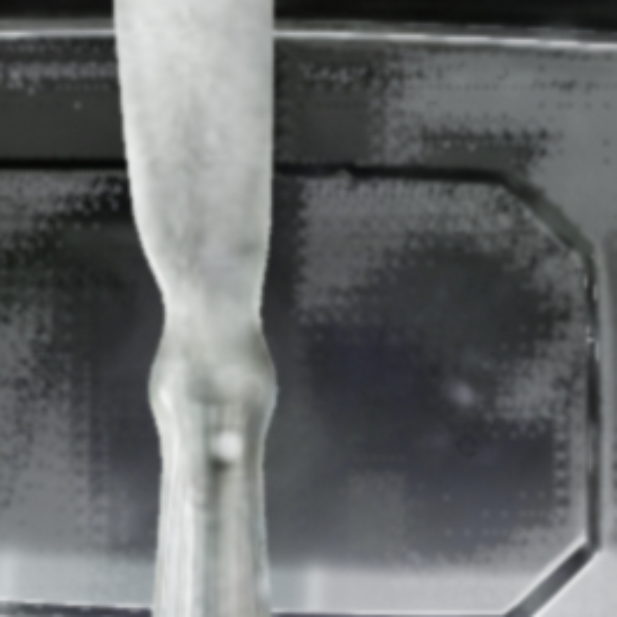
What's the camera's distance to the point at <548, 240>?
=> about 6.3 inches
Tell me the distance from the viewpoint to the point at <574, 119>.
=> about 6.4 inches
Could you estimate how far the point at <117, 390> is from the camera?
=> about 6.4 inches
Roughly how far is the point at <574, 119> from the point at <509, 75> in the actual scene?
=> about 0.5 inches
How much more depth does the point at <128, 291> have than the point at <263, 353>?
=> about 2.4 inches
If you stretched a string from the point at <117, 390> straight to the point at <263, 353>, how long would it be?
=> about 2.6 inches
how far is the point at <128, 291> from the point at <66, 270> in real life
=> about 0.4 inches
